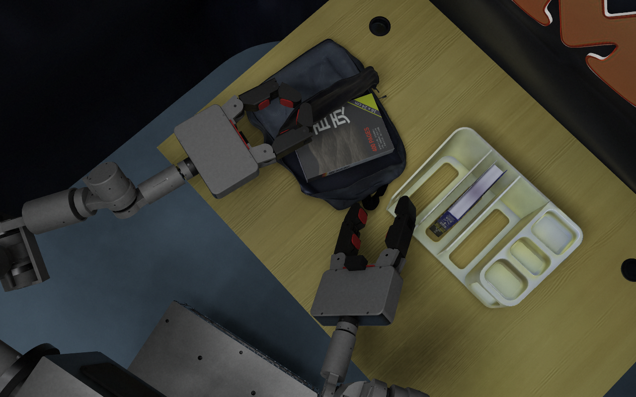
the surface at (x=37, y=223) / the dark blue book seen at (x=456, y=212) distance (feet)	2.9
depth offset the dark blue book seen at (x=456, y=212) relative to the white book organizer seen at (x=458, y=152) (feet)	-0.7
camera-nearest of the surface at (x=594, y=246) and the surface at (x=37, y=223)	surface at (x=37, y=223)
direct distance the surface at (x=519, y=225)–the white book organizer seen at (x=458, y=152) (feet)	0.8
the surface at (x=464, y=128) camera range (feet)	4.7
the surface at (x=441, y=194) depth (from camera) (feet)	5.2
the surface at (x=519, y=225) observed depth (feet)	4.9
